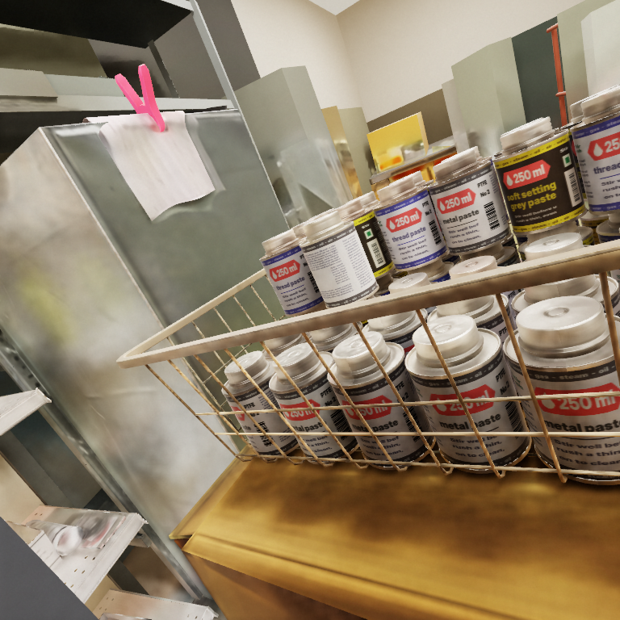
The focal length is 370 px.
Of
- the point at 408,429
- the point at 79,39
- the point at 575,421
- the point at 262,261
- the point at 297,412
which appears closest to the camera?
the point at 575,421

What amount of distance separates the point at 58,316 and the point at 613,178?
0.799 m

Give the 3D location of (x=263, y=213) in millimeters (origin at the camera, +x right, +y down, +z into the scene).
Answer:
(-104, -216, 829)

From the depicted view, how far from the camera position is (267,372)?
373 mm

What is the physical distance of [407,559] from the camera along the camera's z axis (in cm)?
22.5

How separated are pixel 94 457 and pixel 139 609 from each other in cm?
45.7

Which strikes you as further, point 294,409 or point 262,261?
point 262,261

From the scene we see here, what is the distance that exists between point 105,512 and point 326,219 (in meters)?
0.899

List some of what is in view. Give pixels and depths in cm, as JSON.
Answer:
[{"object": "can", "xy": [408, 249], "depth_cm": 42.4}, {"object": "white paper sheet", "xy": [149, 169], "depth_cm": 57.4}, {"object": "small pack", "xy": [98, 531], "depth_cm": 80.9}, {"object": "wire basket", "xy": [553, 270], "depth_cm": 13.6}]

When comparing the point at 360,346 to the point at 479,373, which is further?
the point at 360,346

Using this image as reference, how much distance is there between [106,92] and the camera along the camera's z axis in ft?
4.042

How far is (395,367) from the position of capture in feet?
0.895

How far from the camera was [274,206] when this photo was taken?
2.871 ft

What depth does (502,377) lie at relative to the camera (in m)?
0.239

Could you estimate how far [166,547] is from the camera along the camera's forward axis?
1.081 meters

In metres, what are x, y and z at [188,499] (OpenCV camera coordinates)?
(-0.269, 0.419, 0.820)

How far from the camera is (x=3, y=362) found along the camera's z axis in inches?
32.99

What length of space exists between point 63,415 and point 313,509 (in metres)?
0.876
